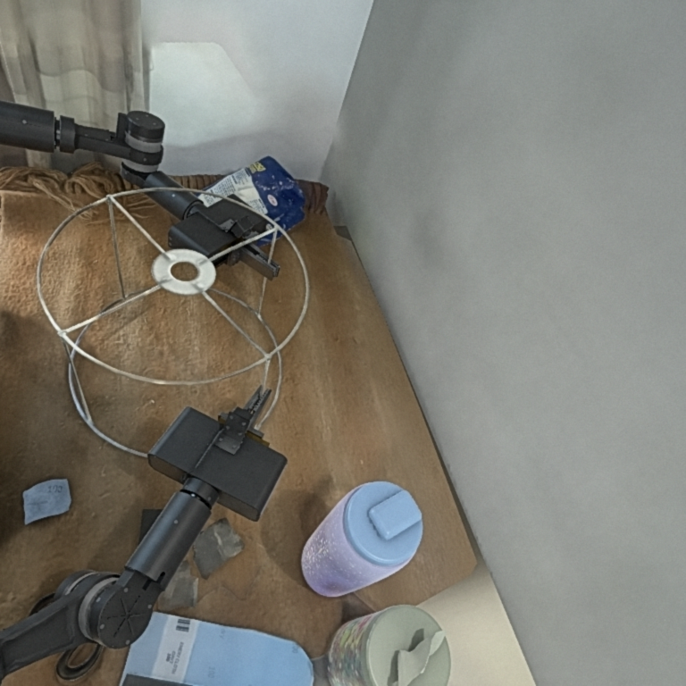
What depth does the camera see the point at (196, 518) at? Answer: I'd say 53 cm.
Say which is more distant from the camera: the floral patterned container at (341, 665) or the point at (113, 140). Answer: The point at (113, 140) is deeper.
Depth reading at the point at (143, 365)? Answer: Roughly 77 cm from the viewpoint.
